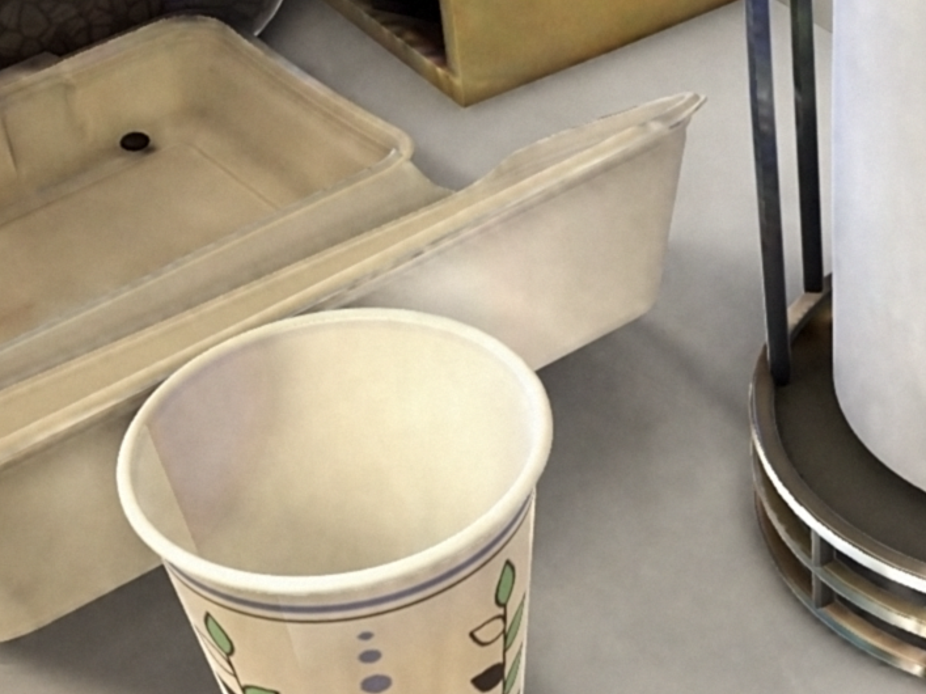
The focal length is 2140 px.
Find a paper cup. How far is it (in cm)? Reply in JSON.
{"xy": [379, 561], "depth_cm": 50.9}
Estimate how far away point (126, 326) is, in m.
0.62
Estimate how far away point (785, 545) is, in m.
0.56
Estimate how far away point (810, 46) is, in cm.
54.5
